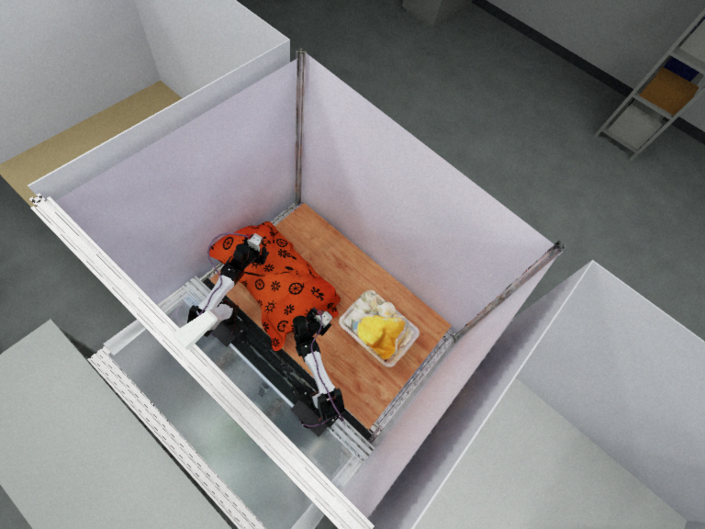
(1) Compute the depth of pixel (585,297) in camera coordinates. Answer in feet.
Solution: About 4.9 feet from the camera.
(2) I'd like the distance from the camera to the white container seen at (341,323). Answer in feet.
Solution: Maybe 6.8 feet.
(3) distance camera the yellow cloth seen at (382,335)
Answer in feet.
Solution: Its depth is about 6.6 feet.
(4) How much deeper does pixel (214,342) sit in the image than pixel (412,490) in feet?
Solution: About 2.8 feet.
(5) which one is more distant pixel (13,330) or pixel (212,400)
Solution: That would be pixel (13,330).
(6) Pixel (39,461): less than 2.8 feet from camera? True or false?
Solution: false
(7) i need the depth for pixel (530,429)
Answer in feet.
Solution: 6.7 feet, roughly.
